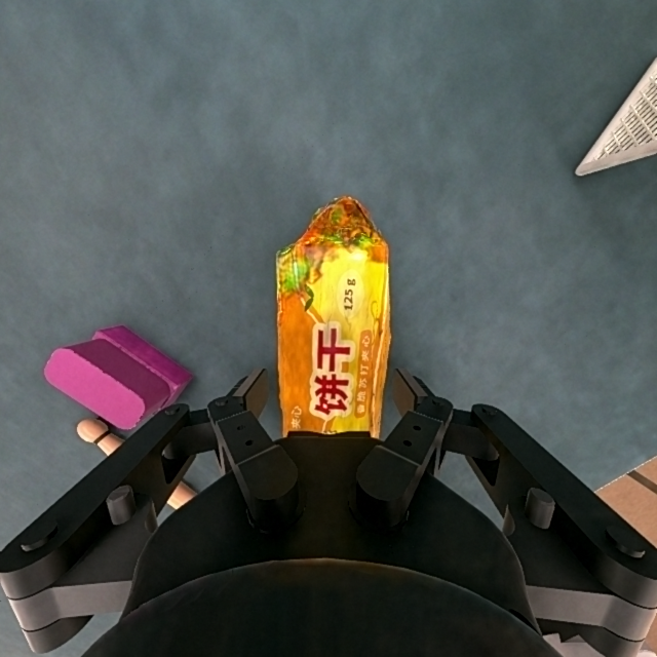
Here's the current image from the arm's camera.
far object the purple toy block seen at 110,370 vs the drumstick seen at 91,427: the drumstick
the yellow biscuit pack seen at 348,277 camera depth: 4 inches
the yellow biscuit pack seen at 348,277–the white mesh wedge seen at 591,157 distance: 7 inches
